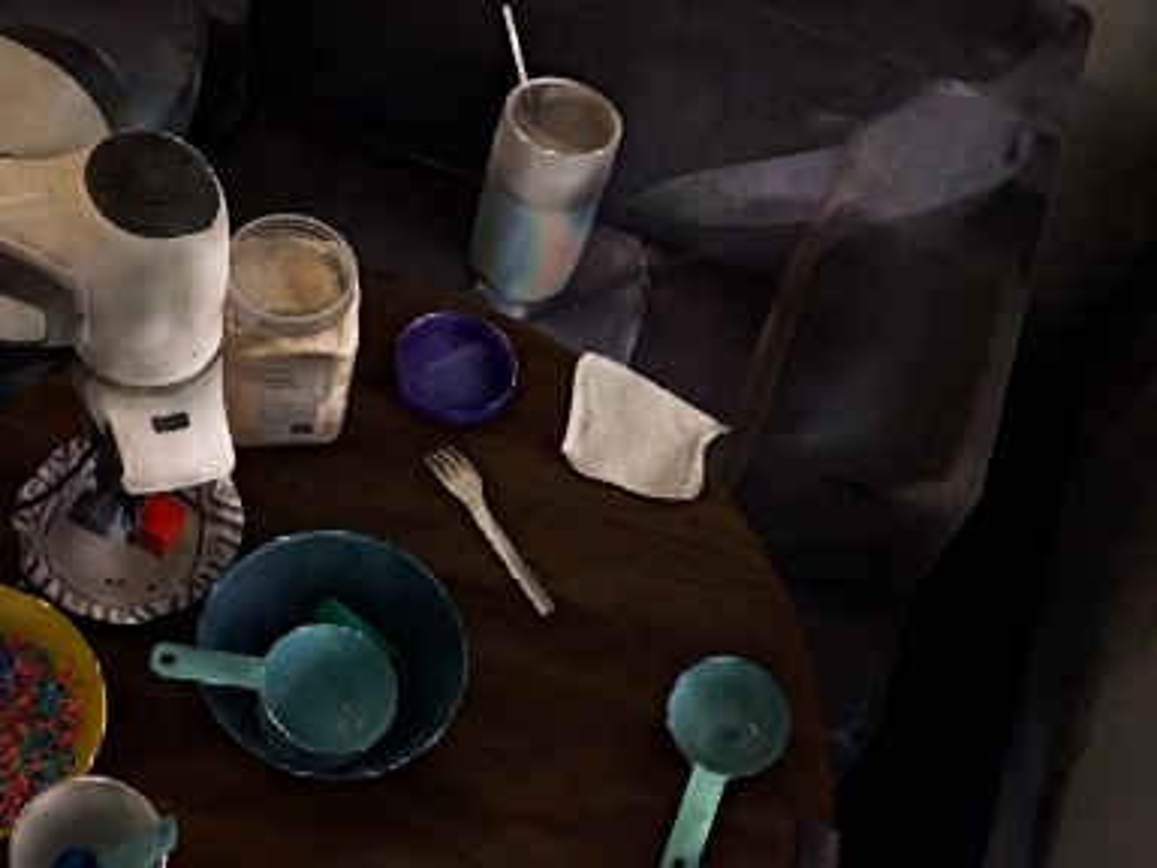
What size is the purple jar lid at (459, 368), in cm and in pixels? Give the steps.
Real size ≈ 9.3 cm
Opposite edges: (395, 347), (511, 386)
Size in the image = √((511 - 395)² + (386 - 347)²) = 122 px
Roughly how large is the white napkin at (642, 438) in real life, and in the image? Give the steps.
Real size ≈ 10.6 cm
Opposite edges: (572, 405), (701, 466)
Size in the image = √((701 - 572)² + (466 - 405)²) = 143 px
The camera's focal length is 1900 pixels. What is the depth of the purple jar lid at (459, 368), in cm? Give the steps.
Depth = focal length · real size / size in the image = 1900 · 9.3 / 122 = 144.8 cm
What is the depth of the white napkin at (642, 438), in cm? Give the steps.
Depth = focal length · real size / size in the image = 1900 · 10.6 / 143 = 140.8 cm
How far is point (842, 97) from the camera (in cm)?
219.6
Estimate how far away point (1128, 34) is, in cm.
239.8
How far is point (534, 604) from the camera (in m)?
1.333
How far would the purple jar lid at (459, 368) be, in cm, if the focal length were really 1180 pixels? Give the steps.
Depth = focal length · real size / size in the image = 1180 · 9.3 / 122 = 90.0 cm
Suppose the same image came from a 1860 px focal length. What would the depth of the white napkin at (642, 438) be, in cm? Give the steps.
Depth = focal length · real size / size in the image = 1860 · 10.6 / 143 = 137.9 cm
